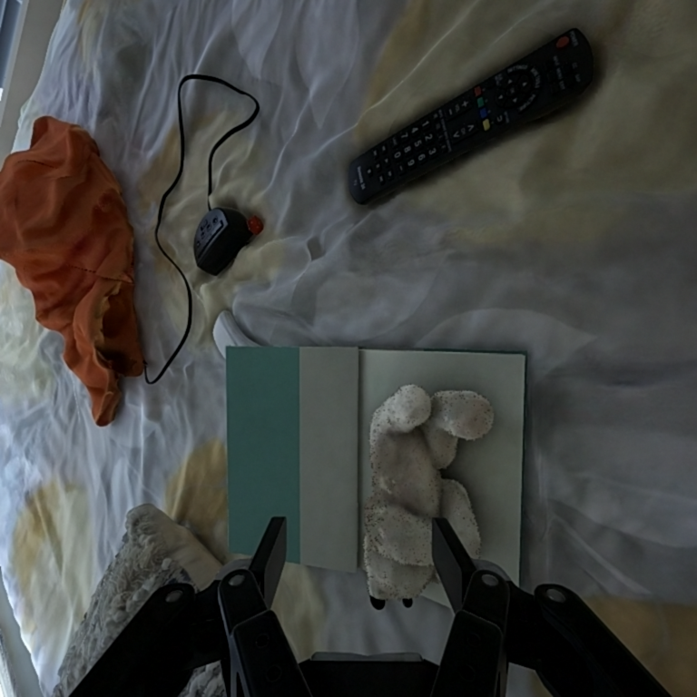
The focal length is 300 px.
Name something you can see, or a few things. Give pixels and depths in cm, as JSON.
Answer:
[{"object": "black tv remote control", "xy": [509, 87], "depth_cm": 24.9}, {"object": "orange blanket", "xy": [73, 196], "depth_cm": 49.0}, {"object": "white plush toy", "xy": [404, 451], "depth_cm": 23.9}, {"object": "black controller", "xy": [212, 240], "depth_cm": 40.9}]

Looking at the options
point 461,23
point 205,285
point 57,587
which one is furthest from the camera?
point 57,587

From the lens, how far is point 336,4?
1.126ft

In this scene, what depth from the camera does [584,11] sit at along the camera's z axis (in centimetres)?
23.4

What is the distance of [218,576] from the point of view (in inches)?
4.39

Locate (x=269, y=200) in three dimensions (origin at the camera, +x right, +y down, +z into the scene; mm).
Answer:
(-104, -194, 390)

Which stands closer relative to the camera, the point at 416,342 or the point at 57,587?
the point at 416,342

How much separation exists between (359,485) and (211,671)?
29.2cm

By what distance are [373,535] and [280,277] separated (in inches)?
11.82

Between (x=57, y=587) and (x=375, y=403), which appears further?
(x=57, y=587)

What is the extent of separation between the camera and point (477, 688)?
6.7 cm

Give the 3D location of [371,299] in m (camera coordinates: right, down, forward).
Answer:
(0.026, -0.055, 0.337)

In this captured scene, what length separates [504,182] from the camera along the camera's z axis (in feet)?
0.85

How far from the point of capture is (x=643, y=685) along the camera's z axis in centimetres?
7.1

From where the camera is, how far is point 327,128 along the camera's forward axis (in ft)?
1.17

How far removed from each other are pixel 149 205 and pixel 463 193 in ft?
1.80

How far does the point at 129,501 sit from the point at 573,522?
2.282 feet

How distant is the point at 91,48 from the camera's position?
565 millimetres
